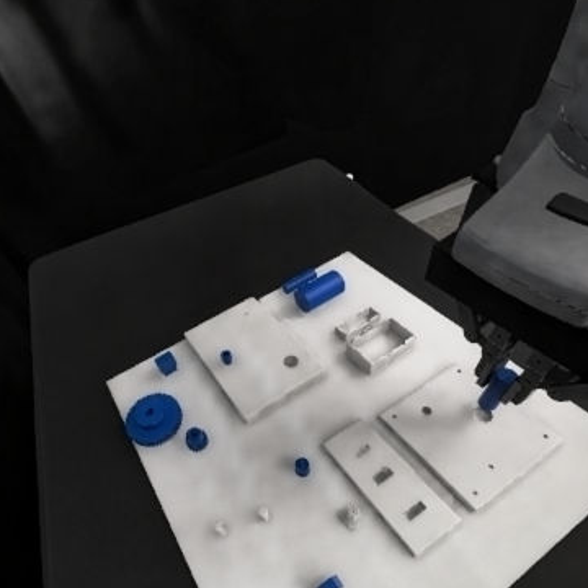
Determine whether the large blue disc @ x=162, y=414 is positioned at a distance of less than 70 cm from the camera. Yes.
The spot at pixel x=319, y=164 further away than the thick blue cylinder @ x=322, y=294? Yes.
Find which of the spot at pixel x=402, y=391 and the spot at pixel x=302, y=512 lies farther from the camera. The spot at pixel x=402, y=391.
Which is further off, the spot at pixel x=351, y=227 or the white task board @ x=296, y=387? The spot at pixel x=351, y=227.
